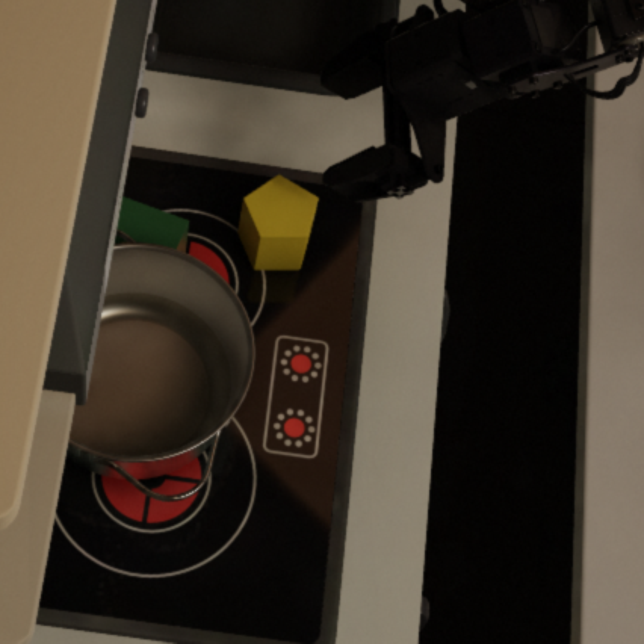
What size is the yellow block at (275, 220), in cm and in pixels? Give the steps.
Actual span ≈ 5.3 cm
Edges: (264, 270), (285, 178)
Span in the image = √((285 − 264)² + (270 − 178)²) = 94 px
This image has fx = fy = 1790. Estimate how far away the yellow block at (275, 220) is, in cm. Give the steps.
Depth = focal length × actual span ÷ span in the image = 1790 × 5.3 ÷ 94 = 100.9 cm
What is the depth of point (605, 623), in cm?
102.6
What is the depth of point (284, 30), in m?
1.136
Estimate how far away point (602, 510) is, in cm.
106.0
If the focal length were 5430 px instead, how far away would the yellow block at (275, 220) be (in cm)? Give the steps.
Depth = focal length × actual span ÷ span in the image = 5430 × 5.3 ÷ 94 = 306.2 cm
